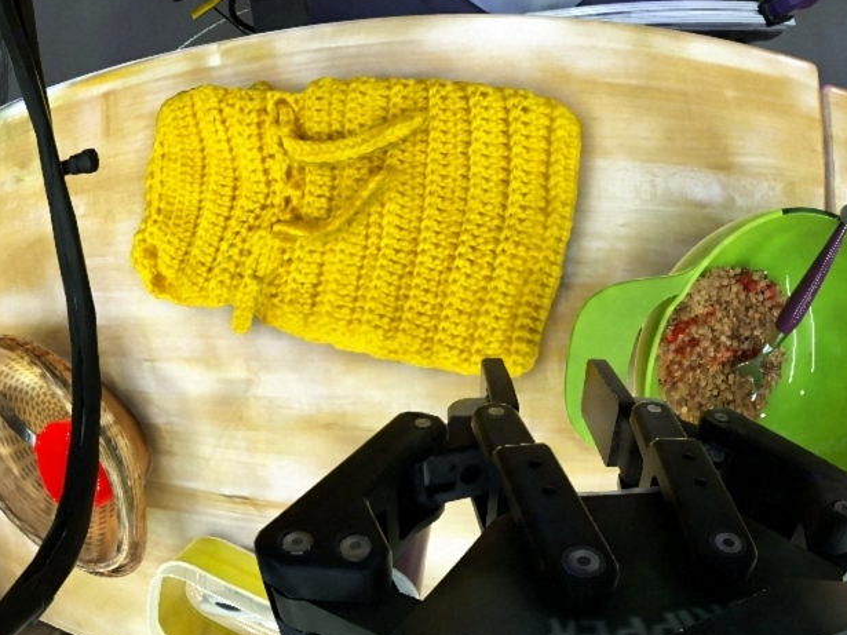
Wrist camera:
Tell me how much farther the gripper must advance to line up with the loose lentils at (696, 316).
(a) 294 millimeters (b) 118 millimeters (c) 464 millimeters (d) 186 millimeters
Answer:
b
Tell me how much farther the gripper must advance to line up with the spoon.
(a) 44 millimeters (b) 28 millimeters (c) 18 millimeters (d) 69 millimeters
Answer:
d
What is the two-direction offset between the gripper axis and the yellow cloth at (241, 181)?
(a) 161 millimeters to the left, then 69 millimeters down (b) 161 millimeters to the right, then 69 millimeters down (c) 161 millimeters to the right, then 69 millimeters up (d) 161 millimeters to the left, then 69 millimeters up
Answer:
d
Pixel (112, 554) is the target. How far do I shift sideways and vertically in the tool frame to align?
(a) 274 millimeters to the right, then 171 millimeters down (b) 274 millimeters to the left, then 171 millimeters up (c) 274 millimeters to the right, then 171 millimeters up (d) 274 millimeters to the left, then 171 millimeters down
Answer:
d
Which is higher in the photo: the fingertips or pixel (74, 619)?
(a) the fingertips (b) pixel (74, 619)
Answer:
a
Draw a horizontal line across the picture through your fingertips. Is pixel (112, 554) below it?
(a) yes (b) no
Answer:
a
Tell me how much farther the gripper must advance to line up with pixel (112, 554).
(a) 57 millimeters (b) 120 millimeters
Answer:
a
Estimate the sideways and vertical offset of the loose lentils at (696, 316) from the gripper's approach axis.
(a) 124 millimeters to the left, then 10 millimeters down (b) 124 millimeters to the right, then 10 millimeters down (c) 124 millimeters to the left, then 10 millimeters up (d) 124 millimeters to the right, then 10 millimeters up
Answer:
b
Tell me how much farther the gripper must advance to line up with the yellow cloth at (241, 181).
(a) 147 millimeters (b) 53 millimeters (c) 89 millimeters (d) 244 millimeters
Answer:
a
